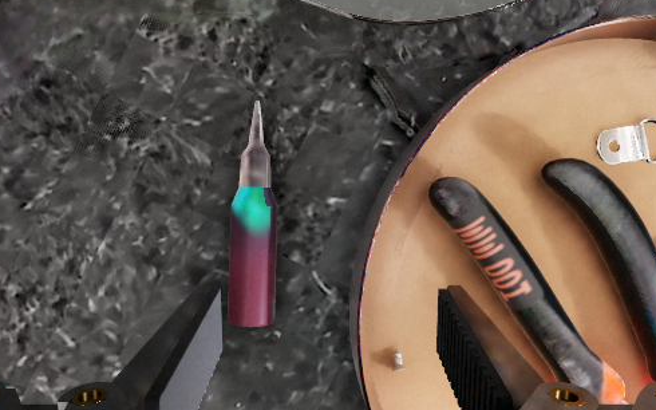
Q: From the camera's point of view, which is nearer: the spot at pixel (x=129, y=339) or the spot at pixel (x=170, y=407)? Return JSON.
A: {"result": "spot at pixel (x=170, y=407)"}
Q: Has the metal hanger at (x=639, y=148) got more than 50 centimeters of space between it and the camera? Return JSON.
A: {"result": false}
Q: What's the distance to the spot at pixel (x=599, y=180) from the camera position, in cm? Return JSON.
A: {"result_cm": 20.7}
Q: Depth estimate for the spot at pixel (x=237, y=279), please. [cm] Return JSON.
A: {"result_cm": 20.7}
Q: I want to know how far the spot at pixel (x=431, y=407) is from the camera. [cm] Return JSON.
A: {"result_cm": 22.5}
